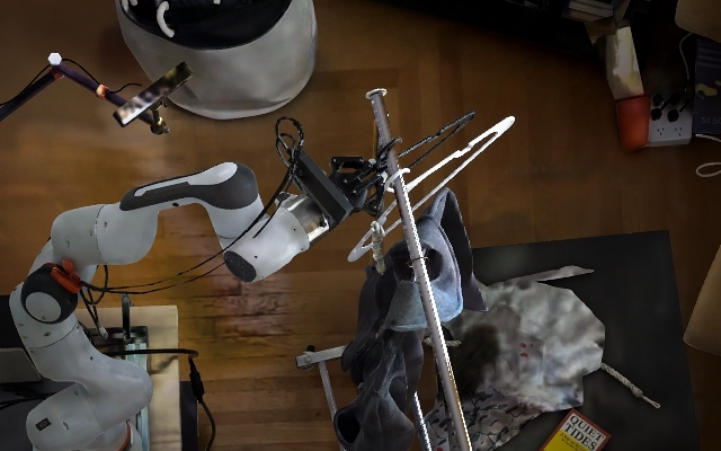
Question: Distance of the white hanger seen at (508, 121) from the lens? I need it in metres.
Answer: 4.47 meters

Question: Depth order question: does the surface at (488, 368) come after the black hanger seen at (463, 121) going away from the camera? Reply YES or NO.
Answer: YES

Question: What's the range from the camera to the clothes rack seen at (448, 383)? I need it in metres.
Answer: 4.21 meters

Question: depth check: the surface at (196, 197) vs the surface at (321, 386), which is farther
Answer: the surface at (321, 386)

